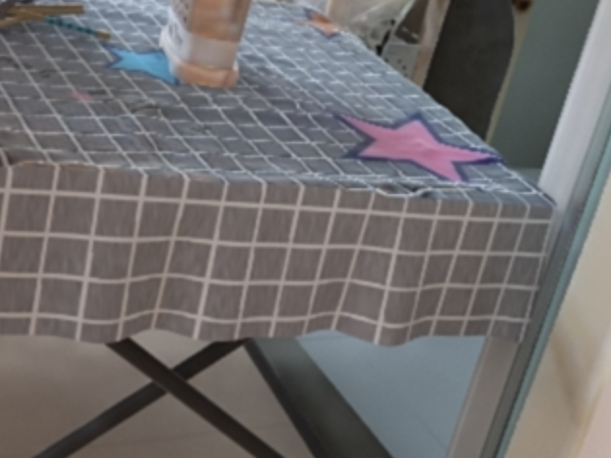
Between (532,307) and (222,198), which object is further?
(532,307)

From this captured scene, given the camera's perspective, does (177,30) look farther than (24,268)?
Yes

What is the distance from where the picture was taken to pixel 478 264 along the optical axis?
1255 millimetres

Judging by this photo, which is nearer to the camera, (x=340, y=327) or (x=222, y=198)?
(x=222, y=198)

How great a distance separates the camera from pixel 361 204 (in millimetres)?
1162

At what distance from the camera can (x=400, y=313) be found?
48.21 inches

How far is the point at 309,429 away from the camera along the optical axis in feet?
5.649

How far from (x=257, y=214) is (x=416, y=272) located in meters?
0.203

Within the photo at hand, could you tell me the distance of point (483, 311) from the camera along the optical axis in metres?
1.293

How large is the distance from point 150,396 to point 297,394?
0.566 metres

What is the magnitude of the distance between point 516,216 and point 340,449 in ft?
2.030

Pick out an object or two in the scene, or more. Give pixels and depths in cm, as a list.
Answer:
- utensil holder [191, 30]: 134.6 cm

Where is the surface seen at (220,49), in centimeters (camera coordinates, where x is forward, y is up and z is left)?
(135.9, 21.8, 10.3)

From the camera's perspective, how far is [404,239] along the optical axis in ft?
3.923

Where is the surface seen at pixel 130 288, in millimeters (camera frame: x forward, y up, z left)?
(1101, -57, 168)

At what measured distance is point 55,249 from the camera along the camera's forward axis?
1.060 metres

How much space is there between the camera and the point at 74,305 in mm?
1087

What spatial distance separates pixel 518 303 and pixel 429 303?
123 mm
